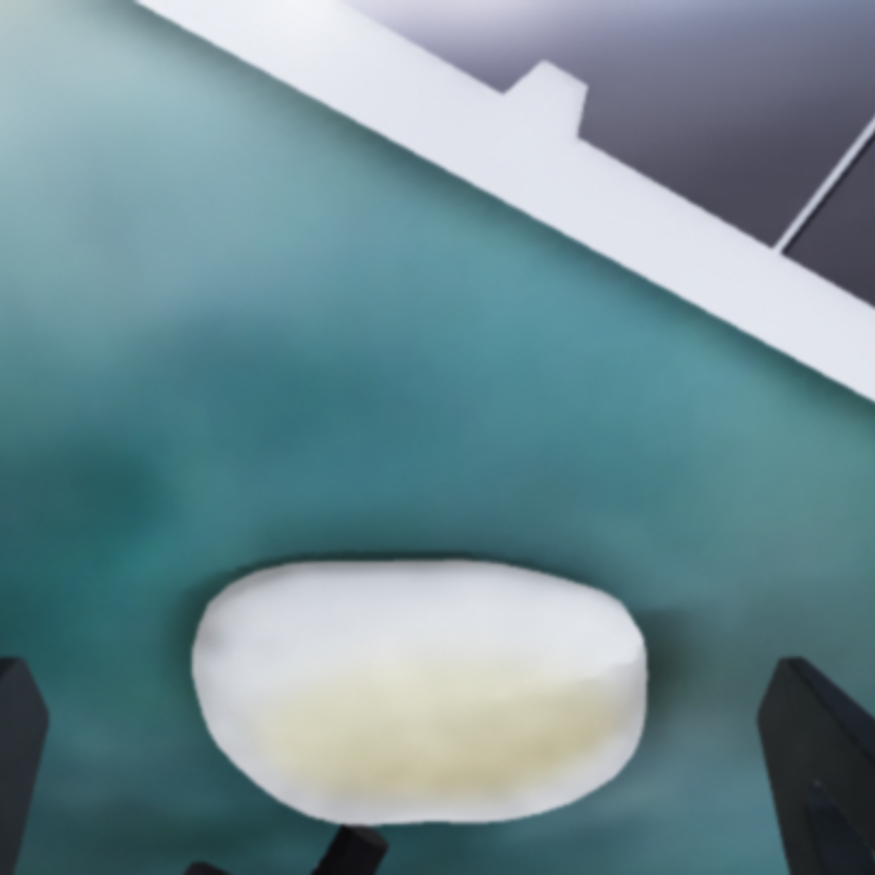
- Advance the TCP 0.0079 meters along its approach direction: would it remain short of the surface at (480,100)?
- Yes.
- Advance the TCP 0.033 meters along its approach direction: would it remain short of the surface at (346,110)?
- No.
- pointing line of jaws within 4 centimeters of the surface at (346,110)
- No.
